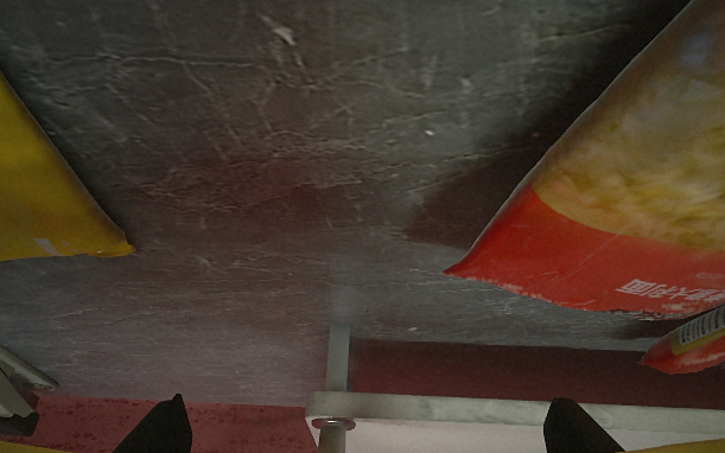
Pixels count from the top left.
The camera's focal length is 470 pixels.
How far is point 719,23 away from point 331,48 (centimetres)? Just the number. 9.5
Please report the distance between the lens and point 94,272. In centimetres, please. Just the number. 28.2
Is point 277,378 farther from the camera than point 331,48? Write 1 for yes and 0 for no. 1
